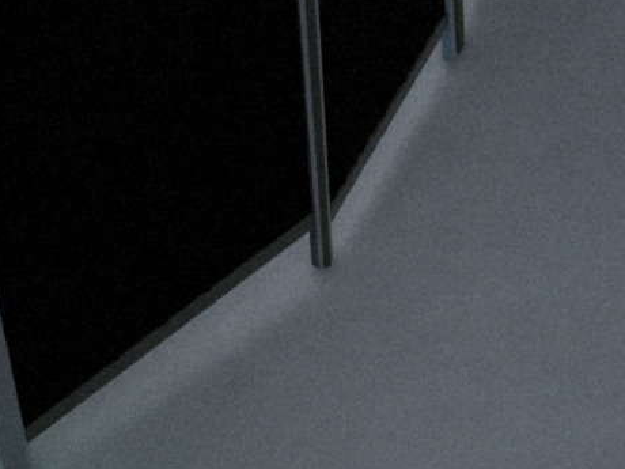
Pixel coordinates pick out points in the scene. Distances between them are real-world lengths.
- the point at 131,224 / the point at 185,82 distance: 0.2 m
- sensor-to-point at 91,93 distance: 4.3 m
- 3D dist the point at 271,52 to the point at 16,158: 0.5 m
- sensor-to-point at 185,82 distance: 4.4 m
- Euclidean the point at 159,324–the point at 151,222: 0.2 m
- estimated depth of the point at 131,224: 4.5 m
